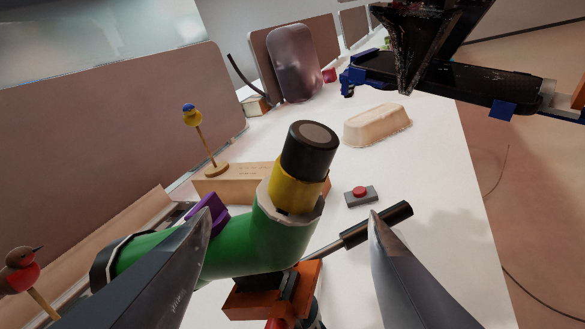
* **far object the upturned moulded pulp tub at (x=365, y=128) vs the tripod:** the upturned moulded pulp tub
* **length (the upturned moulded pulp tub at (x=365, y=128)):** 7.0 in
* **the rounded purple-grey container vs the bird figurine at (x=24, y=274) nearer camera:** the bird figurine
